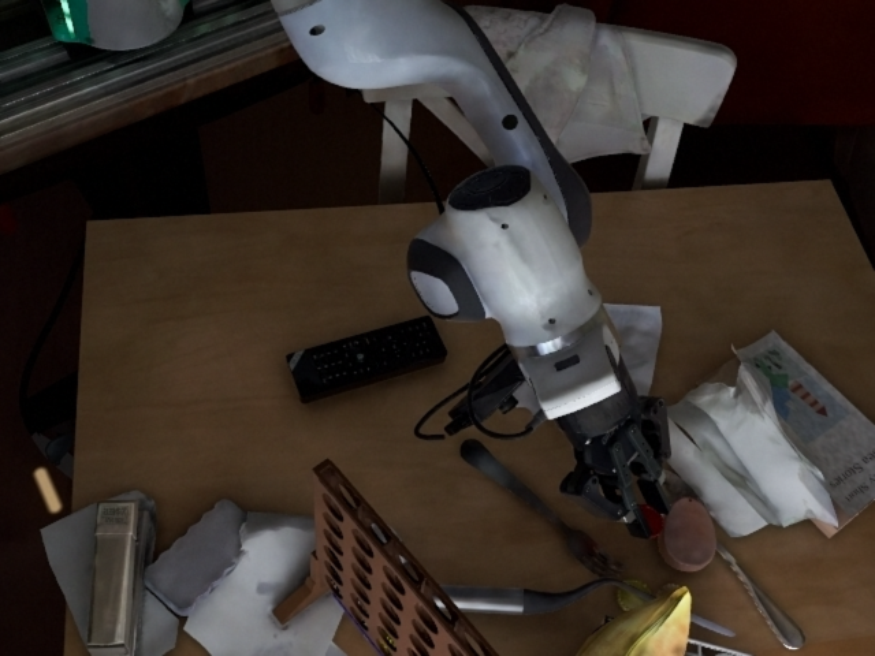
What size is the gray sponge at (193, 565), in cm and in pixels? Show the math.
Real size: about 10.6 cm
Opposite edges: (160, 599), (245, 513)
Size in the image = sqrt((245 - 160)^2 + (599 - 513)^2) = 121 px
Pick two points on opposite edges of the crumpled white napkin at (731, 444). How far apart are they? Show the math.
Real size: about 15.3 cm
Opposite edges: (698, 385), (776, 524)
Size in the image = sqrt((776 - 698)^2 + (524 - 385)^2) = 159 px
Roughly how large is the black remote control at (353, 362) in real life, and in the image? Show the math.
Real size: about 16.2 cm
Opposite edges: (291, 380), (441, 337)
Size in the image = sqrt((441 - 291)^2 + (380 - 337)^2) = 156 px
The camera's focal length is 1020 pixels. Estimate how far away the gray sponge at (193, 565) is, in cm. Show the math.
Depth = focal length * real size / size in the image = 1020 * 10.6 / 121 = 89.4 cm
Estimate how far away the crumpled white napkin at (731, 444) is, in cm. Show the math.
Depth = focal length * real size / size in the image = 1020 * 15.3 / 159 = 98.2 cm
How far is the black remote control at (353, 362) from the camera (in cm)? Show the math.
Depth = focal length * real size / size in the image = 1020 * 16.2 / 156 = 105.9 cm
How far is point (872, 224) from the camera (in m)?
2.194
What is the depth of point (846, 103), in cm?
202.6
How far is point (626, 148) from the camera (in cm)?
124.2
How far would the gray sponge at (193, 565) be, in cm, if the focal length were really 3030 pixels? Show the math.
Depth = focal length * real size / size in the image = 3030 * 10.6 / 121 = 265.4 cm
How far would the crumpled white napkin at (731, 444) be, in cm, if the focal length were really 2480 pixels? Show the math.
Depth = focal length * real size / size in the image = 2480 * 15.3 / 159 = 238.6 cm
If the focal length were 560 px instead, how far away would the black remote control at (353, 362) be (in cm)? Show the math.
Depth = focal length * real size / size in the image = 560 * 16.2 / 156 = 58.2 cm
